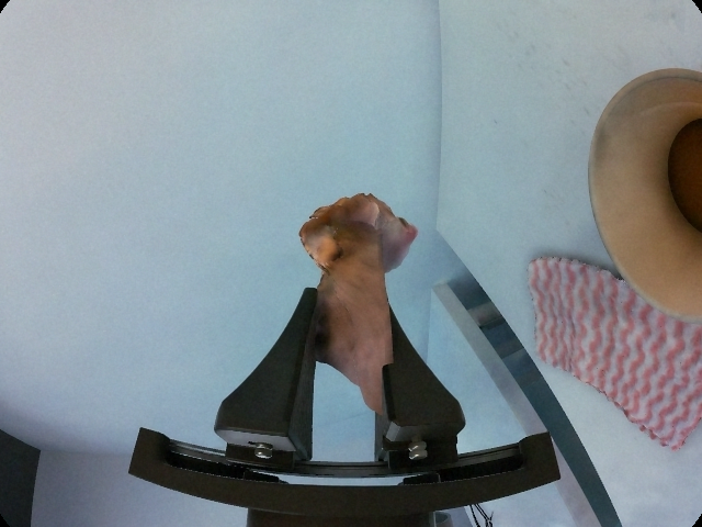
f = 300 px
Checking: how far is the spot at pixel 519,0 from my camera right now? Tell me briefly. Looks like 13 centimeters.
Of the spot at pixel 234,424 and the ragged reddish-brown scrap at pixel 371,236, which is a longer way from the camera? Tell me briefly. the ragged reddish-brown scrap at pixel 371,236
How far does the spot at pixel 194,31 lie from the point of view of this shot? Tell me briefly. I'd estimate 18 centimeters.
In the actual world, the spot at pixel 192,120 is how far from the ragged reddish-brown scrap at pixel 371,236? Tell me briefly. 23 centimeters
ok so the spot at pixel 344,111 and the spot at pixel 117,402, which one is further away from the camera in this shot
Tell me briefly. The spot at pixel 117,402 sits farther back.
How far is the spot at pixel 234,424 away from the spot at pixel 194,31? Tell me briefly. Around 30 centimeters.
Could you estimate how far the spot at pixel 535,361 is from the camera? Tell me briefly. Its depth is about 26 centimeters.
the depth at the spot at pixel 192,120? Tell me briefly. Depth: 24 centimeters.
